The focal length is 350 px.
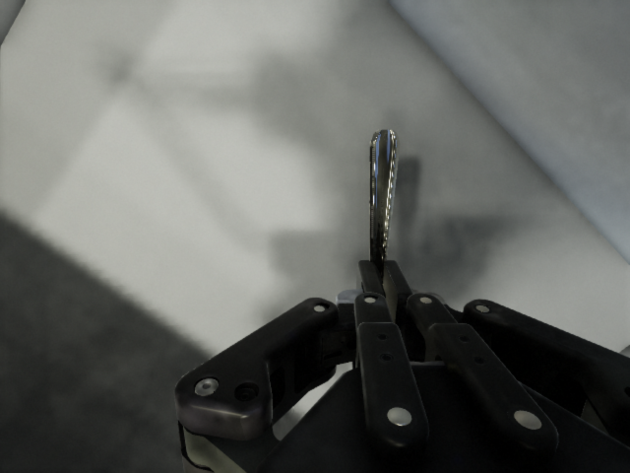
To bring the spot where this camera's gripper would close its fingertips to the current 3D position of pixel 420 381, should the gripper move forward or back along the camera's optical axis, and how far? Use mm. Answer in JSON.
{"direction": "back", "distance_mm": 82}

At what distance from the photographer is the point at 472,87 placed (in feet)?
0.594

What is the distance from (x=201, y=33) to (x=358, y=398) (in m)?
0.183

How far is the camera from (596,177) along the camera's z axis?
160 millimetres

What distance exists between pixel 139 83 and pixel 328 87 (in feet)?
0.325

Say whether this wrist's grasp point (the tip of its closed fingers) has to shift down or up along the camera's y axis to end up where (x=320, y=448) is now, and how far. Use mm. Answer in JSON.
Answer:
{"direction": "down", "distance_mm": 22}

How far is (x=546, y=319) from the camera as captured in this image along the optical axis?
0.756 ft

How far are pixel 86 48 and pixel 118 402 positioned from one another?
0.736 ft

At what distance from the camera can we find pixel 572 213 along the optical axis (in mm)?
208

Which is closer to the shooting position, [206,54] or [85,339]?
[206,54]

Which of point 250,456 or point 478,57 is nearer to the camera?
point 250,456

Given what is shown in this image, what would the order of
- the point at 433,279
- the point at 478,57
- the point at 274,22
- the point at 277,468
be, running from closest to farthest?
the point at 277,468 → the point at 478,57 → the point at 274,22 → the point at 433,279

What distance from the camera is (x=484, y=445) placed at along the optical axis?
0.072 metres

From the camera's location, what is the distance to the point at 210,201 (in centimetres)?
20.4

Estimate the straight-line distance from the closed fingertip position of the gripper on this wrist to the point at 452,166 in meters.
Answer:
0.082

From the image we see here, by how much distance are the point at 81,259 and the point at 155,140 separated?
0.089 meters

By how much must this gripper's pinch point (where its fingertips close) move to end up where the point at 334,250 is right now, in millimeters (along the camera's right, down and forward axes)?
(-18, -12, 42)

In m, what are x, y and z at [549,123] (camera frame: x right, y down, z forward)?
(0.101, -0.049, 0.152)

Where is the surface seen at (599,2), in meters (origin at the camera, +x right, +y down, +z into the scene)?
(0.070, -0.057, 0.086)

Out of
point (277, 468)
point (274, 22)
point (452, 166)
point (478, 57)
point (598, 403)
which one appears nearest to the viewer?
point (277, 468)

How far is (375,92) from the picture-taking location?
0.612 ft

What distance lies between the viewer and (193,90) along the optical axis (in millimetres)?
185

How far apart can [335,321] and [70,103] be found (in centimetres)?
18.3

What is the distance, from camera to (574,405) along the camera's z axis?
0.105 meters

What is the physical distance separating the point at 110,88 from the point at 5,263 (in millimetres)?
128

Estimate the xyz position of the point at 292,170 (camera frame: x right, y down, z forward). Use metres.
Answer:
(-0.013, -0.037, 0.199)

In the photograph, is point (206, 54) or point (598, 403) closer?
point (598, 403)
